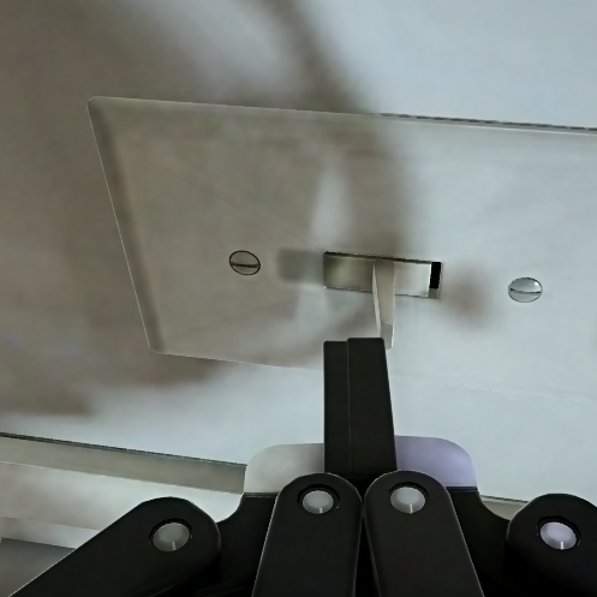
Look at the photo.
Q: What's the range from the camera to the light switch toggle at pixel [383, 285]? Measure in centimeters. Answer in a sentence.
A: Its depth is about 14.4 cm.
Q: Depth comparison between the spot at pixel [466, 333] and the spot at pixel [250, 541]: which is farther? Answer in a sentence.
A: The spot at pixel [466, 333] sits farther back.
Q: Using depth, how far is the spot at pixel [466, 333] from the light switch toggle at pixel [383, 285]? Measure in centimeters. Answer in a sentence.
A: My estimate is 2.7 cm.
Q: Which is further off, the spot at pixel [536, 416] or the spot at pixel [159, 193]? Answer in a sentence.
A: It would be the spot at pixel [536, 416].
